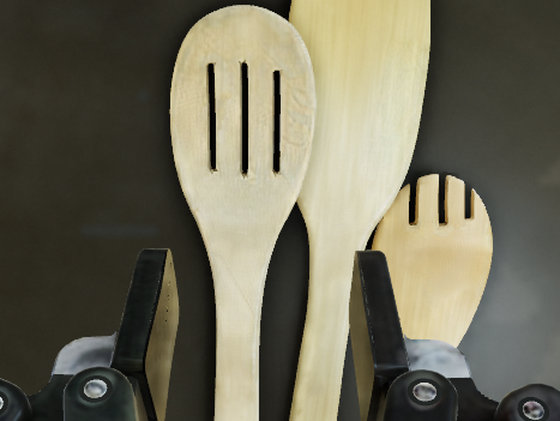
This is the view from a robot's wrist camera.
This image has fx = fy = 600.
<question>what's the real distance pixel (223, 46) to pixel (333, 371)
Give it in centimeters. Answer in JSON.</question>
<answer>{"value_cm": 15.1}</answer>
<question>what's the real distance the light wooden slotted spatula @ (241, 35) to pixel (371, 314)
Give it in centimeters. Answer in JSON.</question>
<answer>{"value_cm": 15.0}</answer>
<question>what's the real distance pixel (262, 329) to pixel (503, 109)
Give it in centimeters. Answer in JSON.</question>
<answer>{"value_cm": 14.6}</answer>
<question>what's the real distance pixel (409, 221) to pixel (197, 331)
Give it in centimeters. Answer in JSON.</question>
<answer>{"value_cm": 10.7}</answer>
